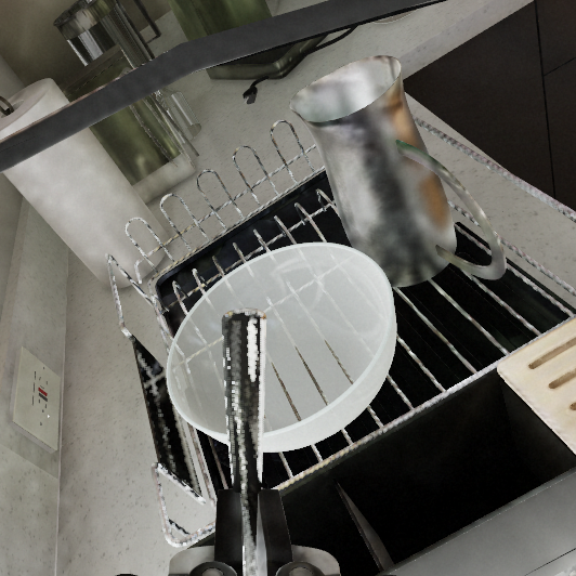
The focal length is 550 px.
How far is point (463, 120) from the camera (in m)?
1.026
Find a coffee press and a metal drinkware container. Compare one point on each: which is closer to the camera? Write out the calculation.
Coffee press: pixel (108, 27), depth ≈ 116.3 cm
Metal drinkware container: pixel (361, 127), depth ≈ 36.6 cm
Depths: 36.6 < 116.3
Closer: metal drinkware container
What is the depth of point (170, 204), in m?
0.957
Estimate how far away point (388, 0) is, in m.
0.059
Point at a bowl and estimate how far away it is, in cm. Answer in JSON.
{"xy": [299, 282], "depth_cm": 48.8}
